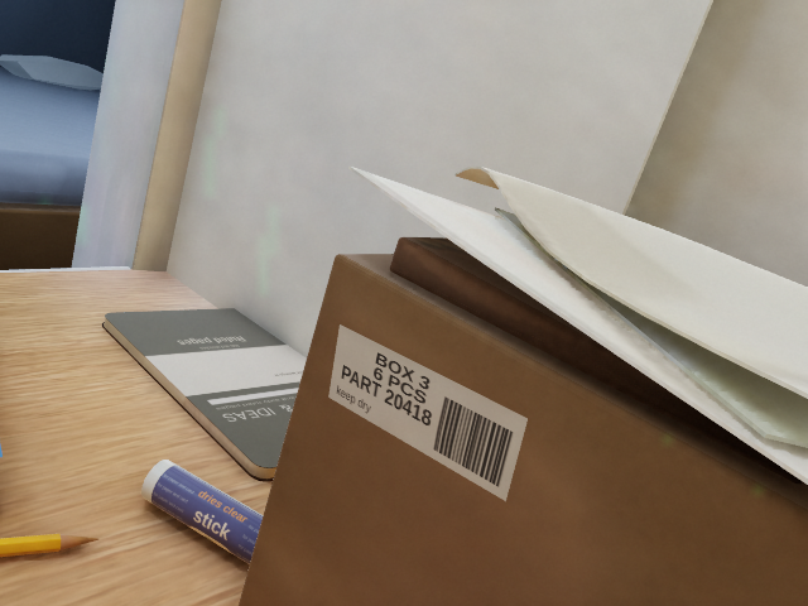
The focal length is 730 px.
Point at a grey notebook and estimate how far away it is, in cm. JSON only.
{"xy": [250, 373], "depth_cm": 51.7}
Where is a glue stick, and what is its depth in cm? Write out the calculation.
Location: (171, 498)
Endpoints: (192, 528), (217, 488)
Size in pixels = √((217 − 192)² + (528 − 488)²) = 47 px
Real size ≈ 2.2 cm
Distance from the camera = focal length × real size / size in pixels = 730 × 2.2 / 47 = 34.2 cm
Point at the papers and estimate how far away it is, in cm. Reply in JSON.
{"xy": [663, 331], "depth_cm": 20.3}
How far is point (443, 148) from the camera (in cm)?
47.0
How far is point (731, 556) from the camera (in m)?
0.16
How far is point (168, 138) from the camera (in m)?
0.64
